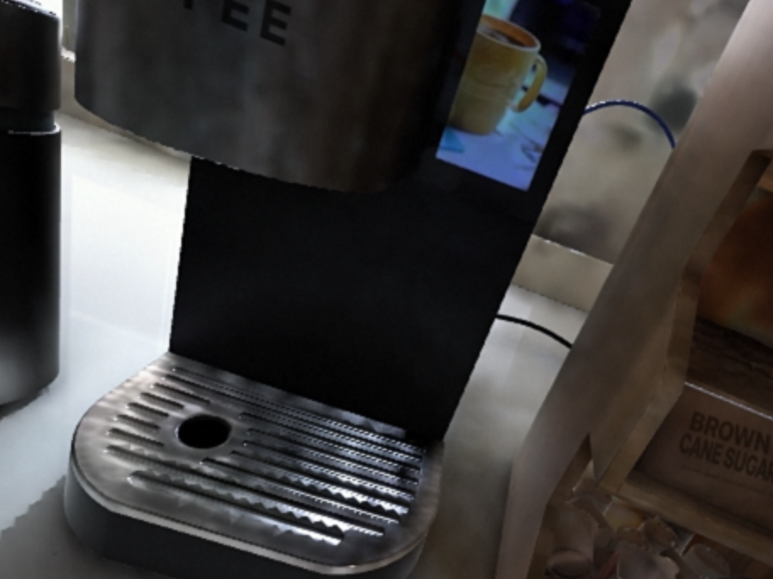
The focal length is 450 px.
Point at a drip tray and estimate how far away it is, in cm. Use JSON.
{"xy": [263, 463], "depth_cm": 25.4}
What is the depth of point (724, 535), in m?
0.176
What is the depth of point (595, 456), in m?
0.196
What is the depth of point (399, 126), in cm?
18.6
